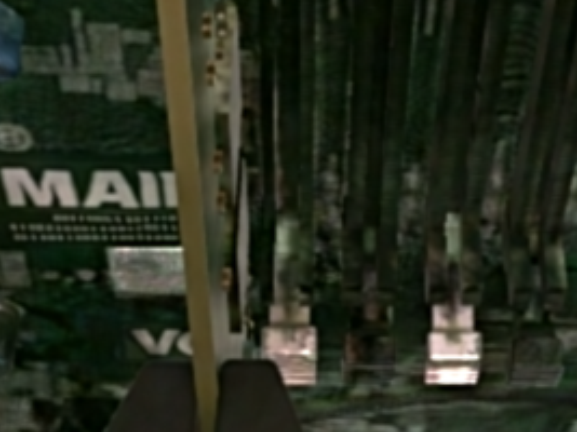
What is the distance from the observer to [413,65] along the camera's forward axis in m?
0.180

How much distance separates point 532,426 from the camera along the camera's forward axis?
247mm

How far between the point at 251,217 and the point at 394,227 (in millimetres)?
19

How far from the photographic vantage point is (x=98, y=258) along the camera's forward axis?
0.213 m

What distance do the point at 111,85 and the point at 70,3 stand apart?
0.046 ft

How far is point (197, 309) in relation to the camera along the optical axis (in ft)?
0.341

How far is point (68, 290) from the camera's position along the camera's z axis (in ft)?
0.718

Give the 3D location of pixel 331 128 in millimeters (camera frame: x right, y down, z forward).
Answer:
(5, -10, 189)

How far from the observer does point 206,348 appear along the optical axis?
0.107m

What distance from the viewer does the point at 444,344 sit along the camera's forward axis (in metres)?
0.194

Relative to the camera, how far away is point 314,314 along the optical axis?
222 millimetres

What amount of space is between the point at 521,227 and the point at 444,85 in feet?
0.091

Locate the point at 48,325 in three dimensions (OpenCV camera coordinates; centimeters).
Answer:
(-3.4, 1.5, 22.6)

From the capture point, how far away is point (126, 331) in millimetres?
227

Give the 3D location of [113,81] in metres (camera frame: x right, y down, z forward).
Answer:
(-0.020, -0.015, 0.183)

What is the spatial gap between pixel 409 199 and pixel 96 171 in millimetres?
39
